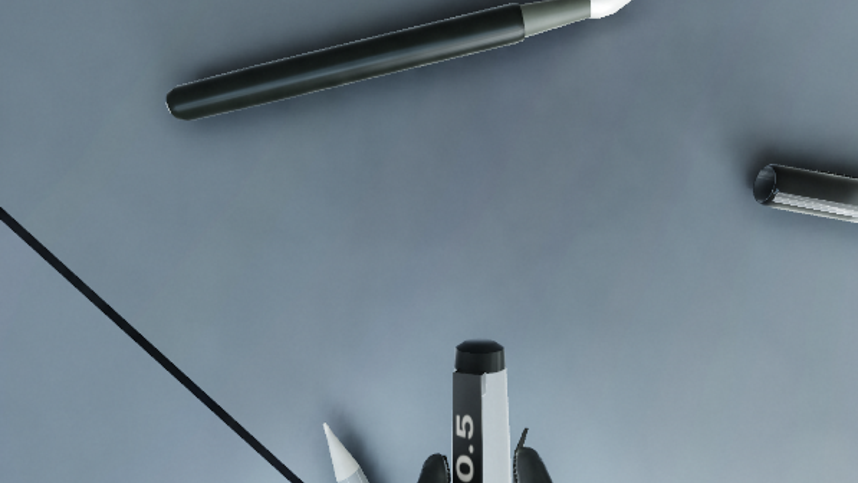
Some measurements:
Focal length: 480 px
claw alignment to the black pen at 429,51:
Left by 1 centimetre; up by 7 centimetres.
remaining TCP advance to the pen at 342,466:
3 centimetres.
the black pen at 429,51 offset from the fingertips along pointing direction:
7 centimetres.
